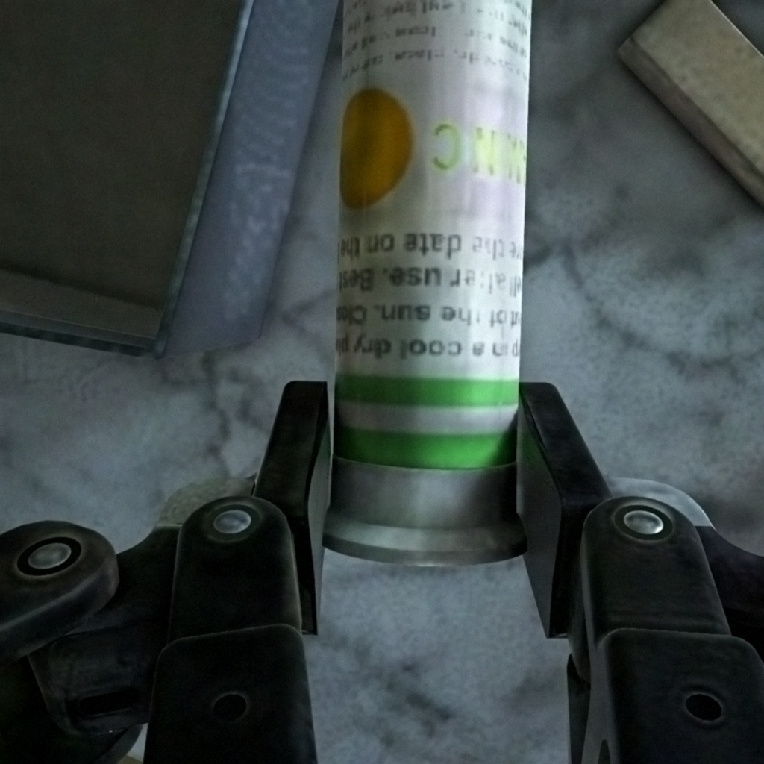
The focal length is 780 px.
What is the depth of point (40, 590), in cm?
7.6
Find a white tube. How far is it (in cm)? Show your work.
Pixel: (399, 324)
Endpoints: (338, 231), (523, 235)
Span in pixels = √((523 - 338)² + (235 - 231)²) = 185 px
True span ≈ 2.7 cm
Depth = focal length · true span / span in pixels = 780 · 2.7 / 185 = 11.4 cm
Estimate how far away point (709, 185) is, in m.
0.254
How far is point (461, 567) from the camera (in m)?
0.264
